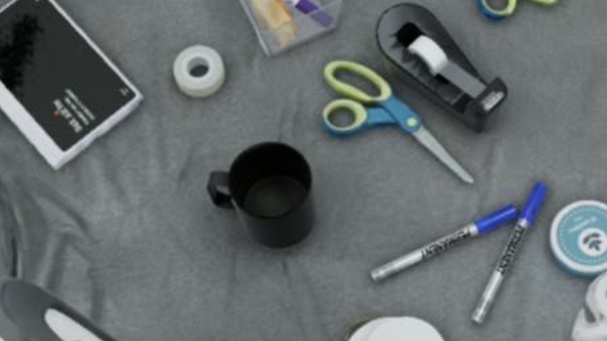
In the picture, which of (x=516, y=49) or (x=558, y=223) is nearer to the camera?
(x=558, y=223)

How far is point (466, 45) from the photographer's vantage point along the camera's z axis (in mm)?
1681

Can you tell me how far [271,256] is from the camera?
160.3 cm

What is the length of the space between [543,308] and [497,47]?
0.302 metres

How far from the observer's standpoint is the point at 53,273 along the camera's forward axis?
5.276 ft

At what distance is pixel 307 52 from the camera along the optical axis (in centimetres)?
169.2

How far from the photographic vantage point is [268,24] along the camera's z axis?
65.67 inches

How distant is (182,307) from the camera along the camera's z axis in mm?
1589

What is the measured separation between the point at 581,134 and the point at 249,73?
0.365 meters

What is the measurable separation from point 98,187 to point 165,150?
3.19 inches

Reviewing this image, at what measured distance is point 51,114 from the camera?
1666mm

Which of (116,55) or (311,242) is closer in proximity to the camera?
(311,242)

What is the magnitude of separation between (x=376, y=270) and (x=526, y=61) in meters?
0.292

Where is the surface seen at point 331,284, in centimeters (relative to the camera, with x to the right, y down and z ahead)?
(2.9, 11.8, 158.7)

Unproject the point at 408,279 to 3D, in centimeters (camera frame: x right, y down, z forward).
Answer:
(10.8, 11.2, 158.2)

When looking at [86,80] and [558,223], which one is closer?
[558,223]

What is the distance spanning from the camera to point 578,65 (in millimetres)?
1663
